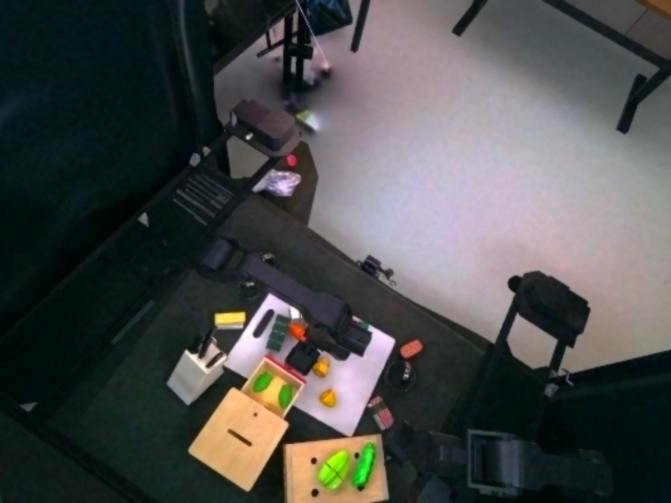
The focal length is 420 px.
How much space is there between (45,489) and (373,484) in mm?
582

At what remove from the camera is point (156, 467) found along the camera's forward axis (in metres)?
0.951

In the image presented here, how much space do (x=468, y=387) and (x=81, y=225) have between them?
1.119 metres

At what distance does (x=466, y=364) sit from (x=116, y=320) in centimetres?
91.0

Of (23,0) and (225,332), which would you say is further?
(225,332)

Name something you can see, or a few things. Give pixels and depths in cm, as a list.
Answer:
- wooden box [233,423]: 91.0 cm
- green toy vegetable [358,478]: 85.8 cm
- open drawer [276,369]: 100.0 cm

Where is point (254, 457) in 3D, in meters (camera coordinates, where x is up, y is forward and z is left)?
(-0.428, 0.889, 0.166)

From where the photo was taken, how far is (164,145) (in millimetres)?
1155

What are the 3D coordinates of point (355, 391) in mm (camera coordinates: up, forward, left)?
(-356, 1076, -53)

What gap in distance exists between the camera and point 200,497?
94.0 centimetres

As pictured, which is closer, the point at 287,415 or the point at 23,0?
the point at 23,0

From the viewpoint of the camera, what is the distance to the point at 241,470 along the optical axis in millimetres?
875

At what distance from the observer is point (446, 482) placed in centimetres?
66.9

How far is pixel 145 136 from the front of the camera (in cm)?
103.4

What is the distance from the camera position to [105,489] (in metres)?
0.872

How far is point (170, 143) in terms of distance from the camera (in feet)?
3.845

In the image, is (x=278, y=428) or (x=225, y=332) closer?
(x=278, y=428)

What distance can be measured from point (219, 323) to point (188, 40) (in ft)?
2.409
